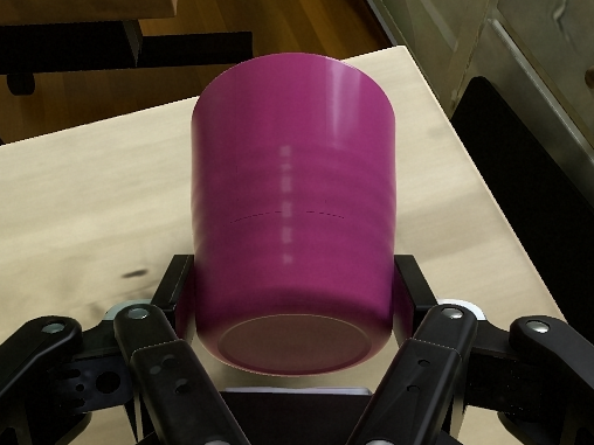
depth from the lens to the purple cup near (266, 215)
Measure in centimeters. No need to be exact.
16 centimeters, roughly.
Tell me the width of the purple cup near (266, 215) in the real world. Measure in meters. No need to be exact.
About 0.06 meters, judging by the image.
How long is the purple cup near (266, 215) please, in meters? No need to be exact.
That's around 0.10 meters.
